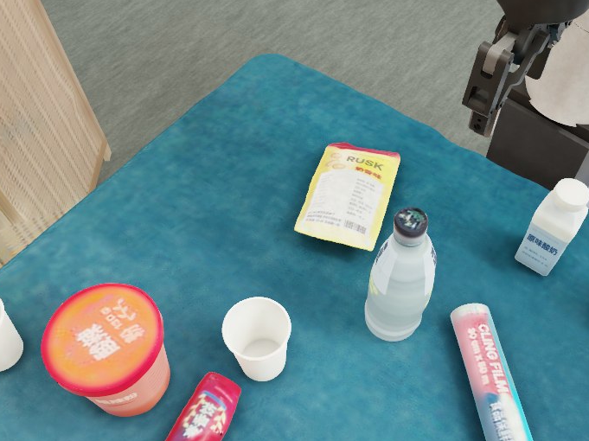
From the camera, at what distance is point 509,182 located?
0.866 m

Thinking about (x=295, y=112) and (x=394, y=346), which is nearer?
(x=394, y=346)

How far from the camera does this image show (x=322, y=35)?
220.2 centimetres

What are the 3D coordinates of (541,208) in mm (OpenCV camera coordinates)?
(272, -13, 708)

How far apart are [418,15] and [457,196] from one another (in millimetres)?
1564

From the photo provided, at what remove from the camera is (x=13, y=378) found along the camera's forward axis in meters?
0.732

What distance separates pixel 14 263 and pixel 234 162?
1.042 ft

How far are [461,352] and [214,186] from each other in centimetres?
39.2

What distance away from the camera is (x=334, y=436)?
681 millimetres

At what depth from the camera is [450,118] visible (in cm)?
196.3

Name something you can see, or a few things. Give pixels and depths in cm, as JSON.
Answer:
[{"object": "plastic food wrap roll", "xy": [478, 359], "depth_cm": 68.3}, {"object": "white bottle", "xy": [547, 248], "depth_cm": 73.9}, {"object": "red snack packet", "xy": [191, 435], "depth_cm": 64.8}, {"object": "white cup", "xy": [249, 335], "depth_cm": 73.0}, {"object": "yellow snack bag", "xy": [330, 200], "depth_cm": 80.2}]

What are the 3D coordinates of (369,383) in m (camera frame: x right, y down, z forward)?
(0.084, 0.182, 0.713)

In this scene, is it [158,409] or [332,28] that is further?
[332,28]

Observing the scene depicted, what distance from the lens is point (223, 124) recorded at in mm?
948

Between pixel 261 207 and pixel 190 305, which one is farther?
pixel 261 207

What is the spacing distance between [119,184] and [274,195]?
0.711 feet

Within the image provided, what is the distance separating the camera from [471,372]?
2.246 ft

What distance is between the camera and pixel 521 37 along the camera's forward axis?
0.489 m
